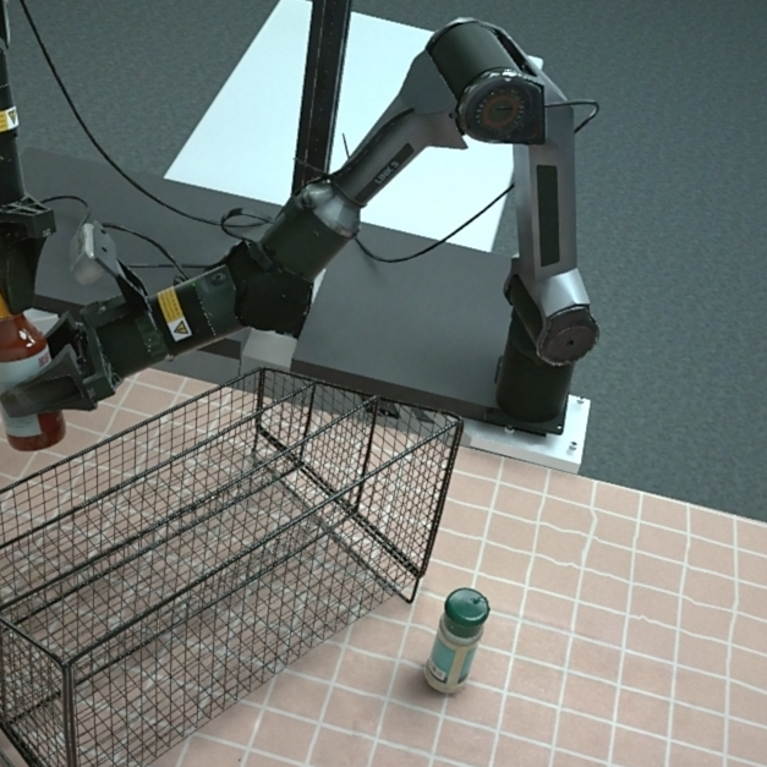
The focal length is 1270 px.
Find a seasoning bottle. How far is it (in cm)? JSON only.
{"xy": [454, 661], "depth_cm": 103.9}
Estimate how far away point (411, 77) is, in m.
1.012
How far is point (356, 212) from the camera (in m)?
1.041
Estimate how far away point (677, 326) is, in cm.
269.8
